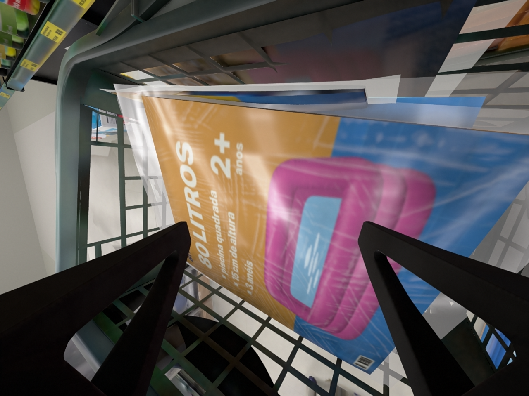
<question>Specify the displacement of the fingertips to the surface at (80, 87), resolved along the gripper's left-right, up-down and forward-back axes.
A: right by 21.2cm, then down by 6.3cm, then forward by 17.4cm B: right by 21.2cm, then up by 6.3cm, then forward by 17.4cm C: left by 21.2cm, then up by 6.3cm, then forward by 17.4cm D: left by 21.2cm, then down by 6.3cm, then forward by 17.4cm</question>
<answer>C</answer>
<question>Would lining up on the surface at (83, 211) mean heading right?
A: Yes B: No</question>
<answer>B</answer>
<question>Approach-axis distance from fingertips to the surface at (83, 211), please.
A: 12.9cm B: 5.9cm C: 2.7cm D: 28.1cm</question>
<answer>A</answer>
<question>How far is the surface at (256, 229) laterally from where the fingertips are (centimeters)?</question>
<answer>left by 1.2cm</answer>
<question>How far away along the pointing direction is the surface at (256, 229) from the gripper fingertips?
A: 6.0cm B: 9.6cm C: 3.8cm D: 15.2cm</question>
<answer>A</answer>
